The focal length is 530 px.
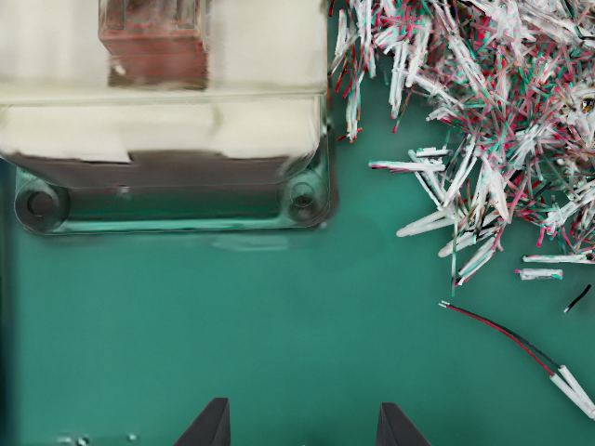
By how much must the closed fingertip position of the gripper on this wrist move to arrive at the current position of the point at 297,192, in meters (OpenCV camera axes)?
(-0.001, -0.051, 0.083)

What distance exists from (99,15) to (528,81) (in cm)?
14.2

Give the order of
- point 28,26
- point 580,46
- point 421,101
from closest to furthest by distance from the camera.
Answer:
point 28,26
point 580,46
point 421,101

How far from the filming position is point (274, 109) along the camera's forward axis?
16.4 cm

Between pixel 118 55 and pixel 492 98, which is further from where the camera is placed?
pixel 492 98

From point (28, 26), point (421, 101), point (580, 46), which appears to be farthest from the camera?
point (421, 101)

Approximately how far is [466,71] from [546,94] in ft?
0.094

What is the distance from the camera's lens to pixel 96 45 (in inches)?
6.20

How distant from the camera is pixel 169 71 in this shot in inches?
6.21

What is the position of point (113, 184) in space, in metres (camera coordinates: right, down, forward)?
(-0.063, -0.013, 0.183)

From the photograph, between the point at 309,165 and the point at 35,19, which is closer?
the point at 35,19

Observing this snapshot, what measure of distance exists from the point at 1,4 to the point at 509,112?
0.171 metres

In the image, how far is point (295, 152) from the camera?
169 mm

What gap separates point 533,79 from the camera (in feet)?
0.621

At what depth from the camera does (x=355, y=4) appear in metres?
0.201

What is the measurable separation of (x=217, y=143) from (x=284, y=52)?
3.4cm

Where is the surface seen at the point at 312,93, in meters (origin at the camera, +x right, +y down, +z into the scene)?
(0.005, -0.039, 0.160)

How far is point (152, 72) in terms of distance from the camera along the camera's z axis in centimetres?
15.8

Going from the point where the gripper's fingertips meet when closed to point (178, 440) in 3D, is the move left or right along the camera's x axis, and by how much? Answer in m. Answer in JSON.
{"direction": "left", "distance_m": 0.021}

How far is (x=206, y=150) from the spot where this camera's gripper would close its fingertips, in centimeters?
9.1

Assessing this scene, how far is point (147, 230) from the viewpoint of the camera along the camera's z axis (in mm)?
190

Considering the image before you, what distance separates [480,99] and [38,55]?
14.9 centimetres

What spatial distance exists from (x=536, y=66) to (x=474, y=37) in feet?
0.081

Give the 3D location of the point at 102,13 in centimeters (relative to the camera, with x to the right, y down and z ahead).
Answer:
(-5.4, -5.8, 14.7)

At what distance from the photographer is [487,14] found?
0.619 ft
